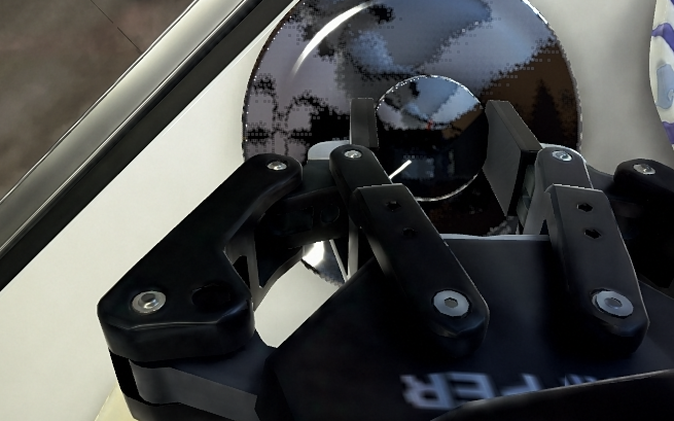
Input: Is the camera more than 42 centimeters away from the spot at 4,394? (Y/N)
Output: N
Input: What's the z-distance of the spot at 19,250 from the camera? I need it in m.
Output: The camera is 0.281 meters from the spot at 19,250.
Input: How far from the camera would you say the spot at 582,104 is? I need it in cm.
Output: Roughly 20.8 centimeters.
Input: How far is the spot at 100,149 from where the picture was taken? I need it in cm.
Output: Roughly 26.8 centimeters.
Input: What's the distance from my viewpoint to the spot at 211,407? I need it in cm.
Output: Roughly 8.4 centimeters.
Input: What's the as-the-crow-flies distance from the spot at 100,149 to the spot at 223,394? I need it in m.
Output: Approximately 0.222 meters.
